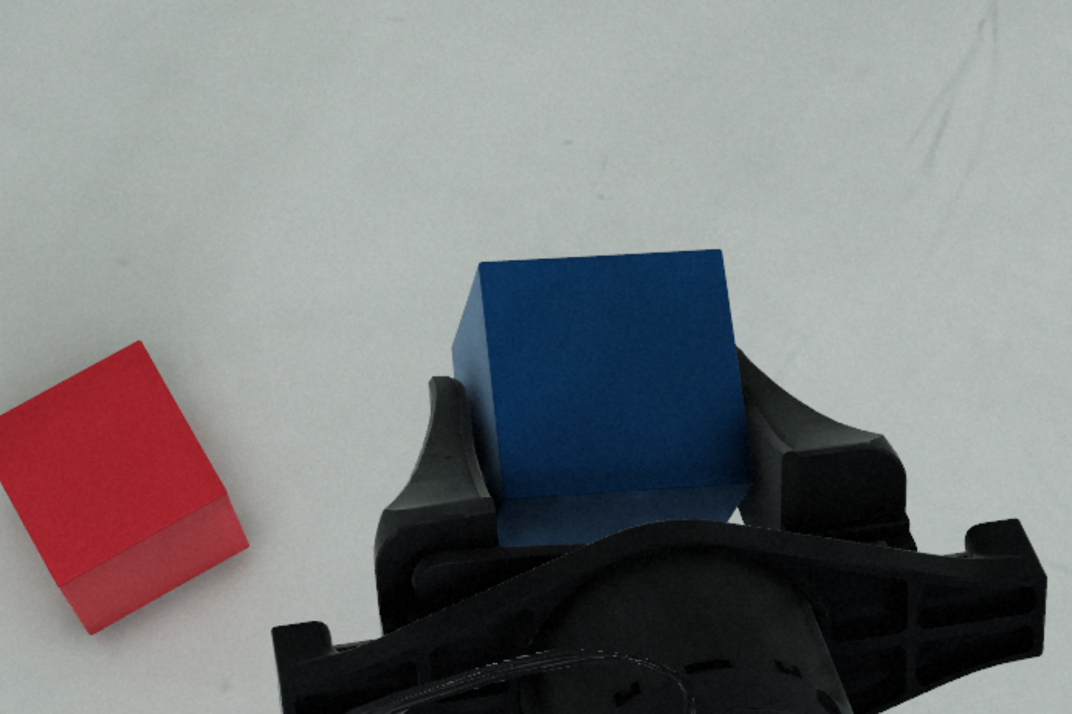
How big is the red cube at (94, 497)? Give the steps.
True span ~ 5.0 cm
Opposite edges: (29, 534), (197, 440)
Span in the image = sqrt((197 - 29)**2 + (534 - 440)**2) = 193 px
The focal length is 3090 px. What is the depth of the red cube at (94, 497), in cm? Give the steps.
Depth = focal length * true span / span in the image = 3090 * 5.0 / 193 = 80.1 cm
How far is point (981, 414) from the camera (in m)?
0.865
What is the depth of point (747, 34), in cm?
91.1
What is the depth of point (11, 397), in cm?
87.0
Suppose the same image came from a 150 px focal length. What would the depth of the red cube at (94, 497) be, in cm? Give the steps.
Depth = focal length * true span / span in the image = 150 * 5.0 / 193 = 3.9 cm
